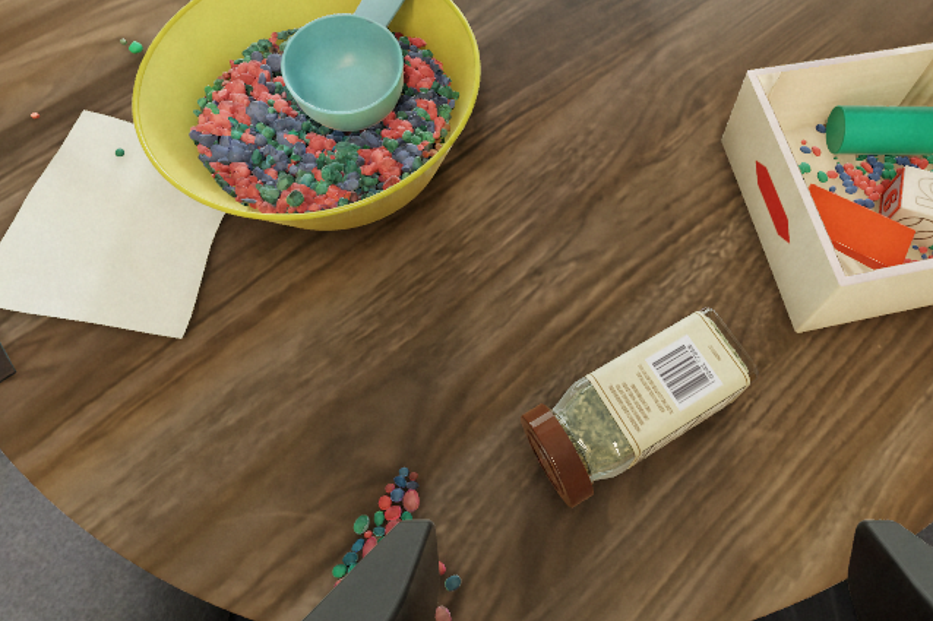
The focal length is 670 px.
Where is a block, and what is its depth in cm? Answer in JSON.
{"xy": [930, 211], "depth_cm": 36.0}
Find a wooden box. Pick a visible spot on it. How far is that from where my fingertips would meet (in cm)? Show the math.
Where the fingertips would meet: pixel (644, 554), depth ≈ 8.3 cm
Wooden box: pixel (768, 173), depth ≈ 36.1 cm
Forward = object depth - fingertip depth = 36.1 - 8.3 = 27.8 cm
Right of the fingertips ≈ 9.8 cm
Down from the fingertips ≈ -8.5 cm
Distance = sqrt(forward^2 + right^2 + down^2) = sqrt(27.8^2 + 9.8^2 + (-8.5)^2) = 30.7 cm
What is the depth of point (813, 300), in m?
0.34
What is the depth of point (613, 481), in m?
0.33
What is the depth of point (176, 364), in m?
0.35
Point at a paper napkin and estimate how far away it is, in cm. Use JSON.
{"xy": [132, 247], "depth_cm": 37.2}
